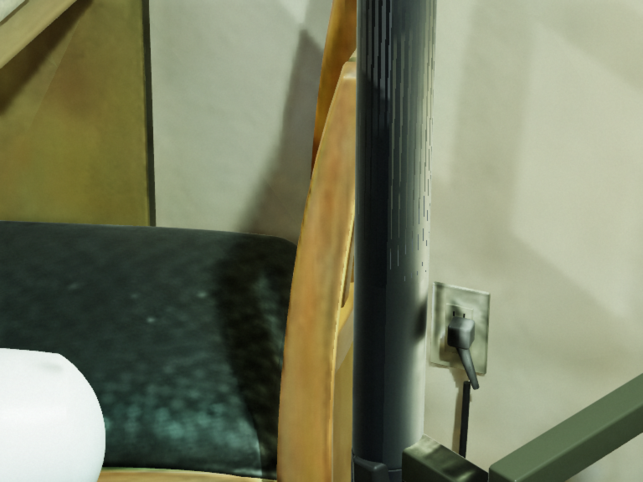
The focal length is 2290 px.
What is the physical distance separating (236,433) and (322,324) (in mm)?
191

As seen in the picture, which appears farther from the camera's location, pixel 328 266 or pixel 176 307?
pixel 176 307

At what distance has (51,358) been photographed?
4.266 ft

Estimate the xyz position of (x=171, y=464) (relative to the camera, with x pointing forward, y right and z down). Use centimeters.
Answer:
(220.9, -14.5, 21.6)

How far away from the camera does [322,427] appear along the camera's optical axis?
6.995 ft

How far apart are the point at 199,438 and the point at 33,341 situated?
211 mm

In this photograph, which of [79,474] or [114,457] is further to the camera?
[114,457]

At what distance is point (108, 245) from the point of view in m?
2.454

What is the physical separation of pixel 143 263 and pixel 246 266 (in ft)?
0.358

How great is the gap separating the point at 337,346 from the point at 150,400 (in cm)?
19.9

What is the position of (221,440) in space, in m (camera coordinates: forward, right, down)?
(2.203, -0.096, 0.192)

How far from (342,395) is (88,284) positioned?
0.405m

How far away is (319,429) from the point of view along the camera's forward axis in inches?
84.01

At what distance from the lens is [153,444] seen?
2.205 meters

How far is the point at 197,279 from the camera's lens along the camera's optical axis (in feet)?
7.853

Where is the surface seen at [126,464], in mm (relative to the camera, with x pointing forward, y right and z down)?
(2210, -189, 216)

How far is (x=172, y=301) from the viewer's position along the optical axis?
2.351 meters

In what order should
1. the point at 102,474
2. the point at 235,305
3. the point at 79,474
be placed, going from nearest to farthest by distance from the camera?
the point at 79,474, the point at 102,474, the point at 235,305

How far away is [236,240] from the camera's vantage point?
248.1cm

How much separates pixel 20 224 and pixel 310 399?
1.766 ft

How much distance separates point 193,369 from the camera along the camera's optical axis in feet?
7.419

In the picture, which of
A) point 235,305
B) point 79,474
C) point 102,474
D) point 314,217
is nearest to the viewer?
point 79,474

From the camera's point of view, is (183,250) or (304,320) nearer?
(304,320)
